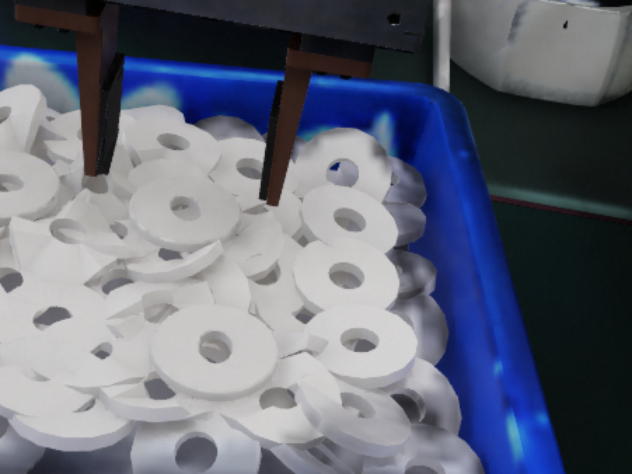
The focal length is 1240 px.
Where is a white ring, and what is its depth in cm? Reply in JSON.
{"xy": [152, 198], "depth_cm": 47.9}
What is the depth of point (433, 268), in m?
0.491
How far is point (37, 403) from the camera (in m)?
0.388
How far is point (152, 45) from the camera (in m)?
0.633
